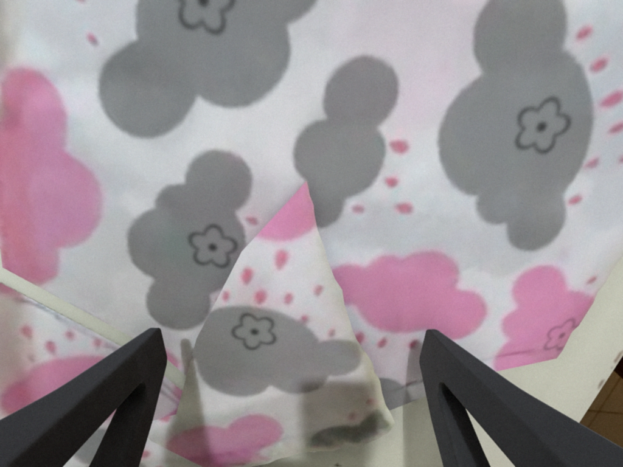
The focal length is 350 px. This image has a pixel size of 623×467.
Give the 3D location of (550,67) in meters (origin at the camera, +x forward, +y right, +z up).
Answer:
(0.093, 0.063, 0.044)

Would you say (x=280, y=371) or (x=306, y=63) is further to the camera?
(x=280, y=371)

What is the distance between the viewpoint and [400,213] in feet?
0.358

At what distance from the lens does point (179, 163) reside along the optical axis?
0.334 ft

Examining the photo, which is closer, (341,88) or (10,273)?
(341,88)

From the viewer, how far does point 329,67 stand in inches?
3.66

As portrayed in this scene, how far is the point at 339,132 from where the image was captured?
9.9cm

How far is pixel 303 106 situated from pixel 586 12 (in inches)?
2.91

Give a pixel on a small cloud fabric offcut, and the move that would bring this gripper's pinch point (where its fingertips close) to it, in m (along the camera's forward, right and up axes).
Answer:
[287, 359], offset (0.017, -0.004, -0.011)

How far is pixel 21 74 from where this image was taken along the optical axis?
0.093m

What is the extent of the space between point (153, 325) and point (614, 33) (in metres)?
0.159

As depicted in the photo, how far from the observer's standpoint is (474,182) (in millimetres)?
105

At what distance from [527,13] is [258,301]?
10.8 cm

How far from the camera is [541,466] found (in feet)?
0.192

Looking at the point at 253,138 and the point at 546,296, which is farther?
the point at 546,296

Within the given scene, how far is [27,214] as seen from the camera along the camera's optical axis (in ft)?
0.352

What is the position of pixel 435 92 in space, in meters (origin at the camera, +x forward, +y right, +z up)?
(0.096, 0.033, 0.038)

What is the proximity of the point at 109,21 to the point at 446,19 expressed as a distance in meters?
0.084
